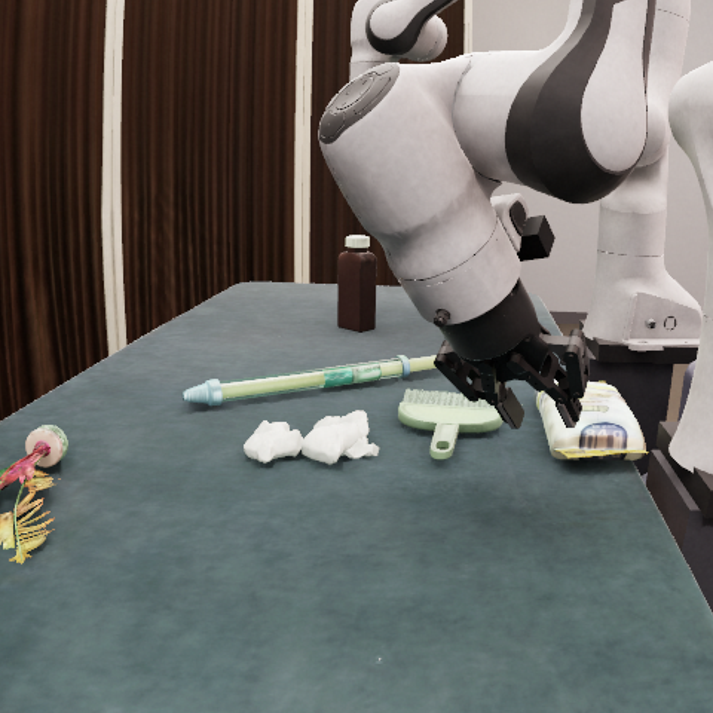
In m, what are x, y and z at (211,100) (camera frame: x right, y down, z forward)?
(-0.370, -0.641, 1.651)

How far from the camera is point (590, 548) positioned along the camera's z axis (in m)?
0.509

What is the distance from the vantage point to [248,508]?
1.901ft

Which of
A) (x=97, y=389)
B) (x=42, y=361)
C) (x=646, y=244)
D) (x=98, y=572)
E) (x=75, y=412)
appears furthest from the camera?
(x=42, y=361)

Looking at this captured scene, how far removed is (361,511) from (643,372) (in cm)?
64.5

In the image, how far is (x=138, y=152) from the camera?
1586 mm

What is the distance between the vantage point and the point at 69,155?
1466 millimetres

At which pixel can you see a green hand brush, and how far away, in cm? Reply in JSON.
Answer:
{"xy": [484, 419], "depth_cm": 74.3}

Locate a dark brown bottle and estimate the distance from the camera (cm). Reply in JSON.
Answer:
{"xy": [351, 300], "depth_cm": 117.6}

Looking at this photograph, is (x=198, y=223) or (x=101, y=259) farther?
(x=198, y=223)

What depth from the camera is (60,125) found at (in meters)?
1.431

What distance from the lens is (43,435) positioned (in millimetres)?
622

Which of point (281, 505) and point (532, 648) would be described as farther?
point (281, 505)

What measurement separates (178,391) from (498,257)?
1.712ft

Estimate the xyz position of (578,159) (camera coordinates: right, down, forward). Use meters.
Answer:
(0.131, -0.115, 0.385)

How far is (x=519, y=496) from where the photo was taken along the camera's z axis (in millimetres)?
600

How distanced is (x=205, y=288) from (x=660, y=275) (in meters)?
1.151

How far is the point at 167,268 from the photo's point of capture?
170.0cm

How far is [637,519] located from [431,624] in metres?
0.229
